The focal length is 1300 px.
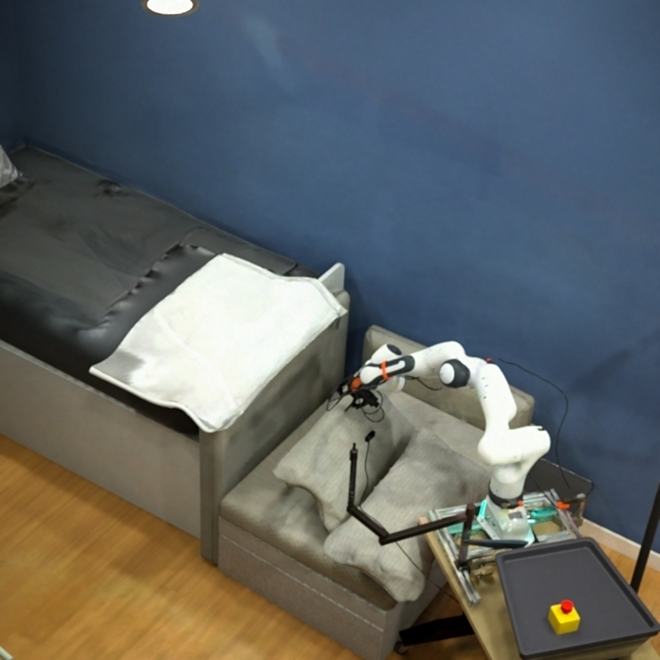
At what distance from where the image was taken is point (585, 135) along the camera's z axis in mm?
4647

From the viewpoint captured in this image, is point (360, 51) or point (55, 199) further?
point (55, 199)

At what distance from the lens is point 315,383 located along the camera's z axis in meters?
5.49

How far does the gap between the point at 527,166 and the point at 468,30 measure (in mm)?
550

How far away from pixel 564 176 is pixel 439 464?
117.2 cm

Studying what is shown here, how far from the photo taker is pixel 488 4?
4.60m

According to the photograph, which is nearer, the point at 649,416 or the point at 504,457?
the point at 504,457

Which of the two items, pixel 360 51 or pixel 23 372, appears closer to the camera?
pixel 360 51

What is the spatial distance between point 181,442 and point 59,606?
80.1 centimetres

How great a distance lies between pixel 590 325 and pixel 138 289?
185.8 centimetres

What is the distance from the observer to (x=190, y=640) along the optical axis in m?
5.02

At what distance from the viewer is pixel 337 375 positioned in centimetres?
569.8

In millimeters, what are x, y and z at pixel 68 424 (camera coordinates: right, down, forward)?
(-1118, 404, 5549)

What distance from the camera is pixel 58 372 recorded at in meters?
5.42

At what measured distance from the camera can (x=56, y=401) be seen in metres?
5.51

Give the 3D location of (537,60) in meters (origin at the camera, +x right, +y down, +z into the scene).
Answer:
(0.738, -0.957, 4.604)

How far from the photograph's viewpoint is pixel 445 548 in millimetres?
4440
